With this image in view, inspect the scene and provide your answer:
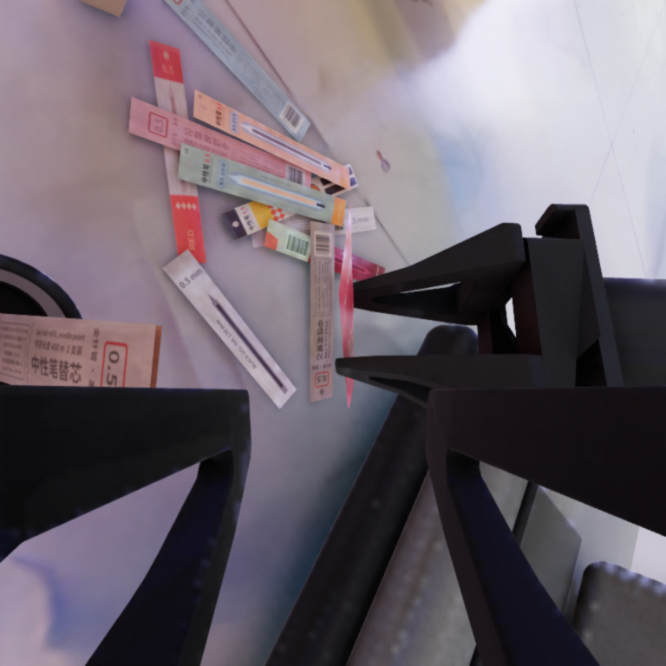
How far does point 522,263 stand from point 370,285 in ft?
0.202

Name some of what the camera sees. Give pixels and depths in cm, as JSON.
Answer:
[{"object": "pink pen packet", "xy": [150, 125], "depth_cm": 31.6}, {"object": "light blue pen packet", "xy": [187, 13], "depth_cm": 33.6}, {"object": "beige pen packet", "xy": [320, 237], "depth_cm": 42.0}, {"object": "white pen packet", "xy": [197, 288], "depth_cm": 34.6}, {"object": "pale green pen packet", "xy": [320, 205], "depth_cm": 41.8}, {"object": "peach pen packet", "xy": [234, 127], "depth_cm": 36.0}]

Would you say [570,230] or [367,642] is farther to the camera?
[367,642]

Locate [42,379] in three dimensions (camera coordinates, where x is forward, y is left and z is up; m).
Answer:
(0.185, 0.133, -0.021)

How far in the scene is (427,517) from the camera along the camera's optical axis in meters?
0.350

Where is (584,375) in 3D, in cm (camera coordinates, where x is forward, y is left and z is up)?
(15.4, -9.6, -1.6)

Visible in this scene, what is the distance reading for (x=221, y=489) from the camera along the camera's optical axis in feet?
0.219

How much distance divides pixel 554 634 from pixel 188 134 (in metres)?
0.378

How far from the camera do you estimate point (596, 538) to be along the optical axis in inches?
18.81

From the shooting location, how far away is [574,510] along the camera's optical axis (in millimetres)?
429

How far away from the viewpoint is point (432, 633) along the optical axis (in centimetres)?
30.0

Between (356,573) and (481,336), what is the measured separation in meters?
0.260

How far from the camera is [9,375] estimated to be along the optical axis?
206 mm

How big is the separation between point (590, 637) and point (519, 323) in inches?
14.70

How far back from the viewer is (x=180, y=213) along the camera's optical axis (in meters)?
0.337

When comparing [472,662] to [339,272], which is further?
[339,272]

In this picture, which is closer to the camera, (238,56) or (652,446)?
(652,446)

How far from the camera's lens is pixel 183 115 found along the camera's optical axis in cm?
33.6
